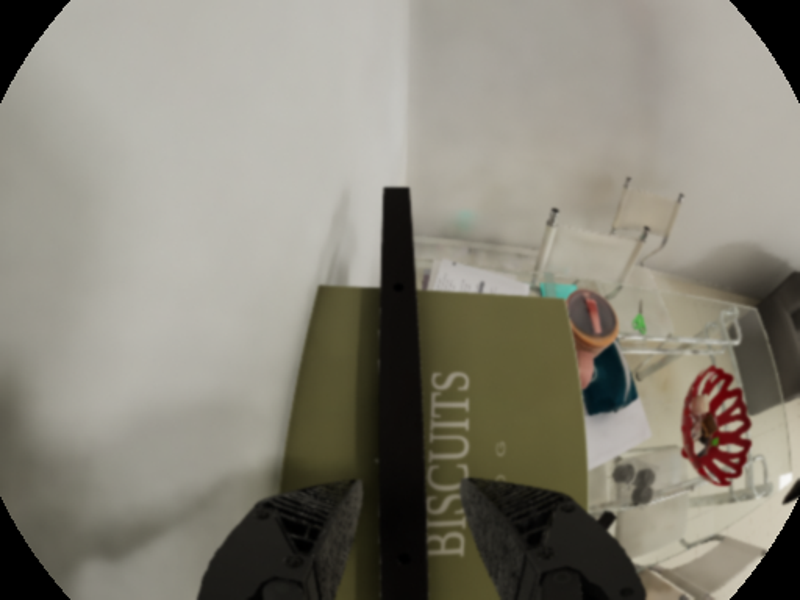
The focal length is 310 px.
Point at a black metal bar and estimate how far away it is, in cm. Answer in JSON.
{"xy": [410, 499], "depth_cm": 13.8}
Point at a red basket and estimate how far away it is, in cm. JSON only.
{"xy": [722, 417], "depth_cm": 46.3}
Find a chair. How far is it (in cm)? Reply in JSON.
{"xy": [630, 213], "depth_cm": 97.9}
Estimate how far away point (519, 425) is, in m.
0.181
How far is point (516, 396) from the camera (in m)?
0.192
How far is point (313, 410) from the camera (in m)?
0.185
